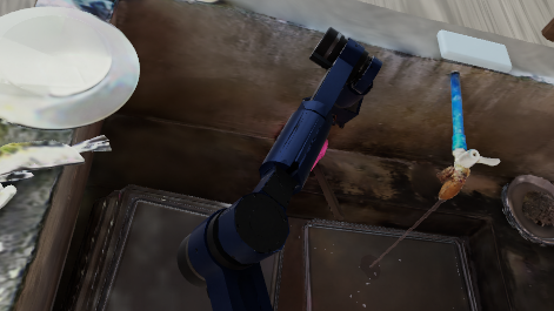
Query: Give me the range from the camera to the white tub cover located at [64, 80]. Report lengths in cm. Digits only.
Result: 80.9
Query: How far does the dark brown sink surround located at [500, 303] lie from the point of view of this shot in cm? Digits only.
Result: 136.8
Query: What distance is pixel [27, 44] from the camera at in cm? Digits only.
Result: 82.4
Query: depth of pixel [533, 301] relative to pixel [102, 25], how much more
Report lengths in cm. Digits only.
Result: 45.4
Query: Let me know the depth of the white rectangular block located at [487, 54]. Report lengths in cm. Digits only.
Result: 116.9
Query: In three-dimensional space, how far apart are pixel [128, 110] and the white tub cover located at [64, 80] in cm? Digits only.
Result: 50.2
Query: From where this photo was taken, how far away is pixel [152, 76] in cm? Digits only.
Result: 120.6
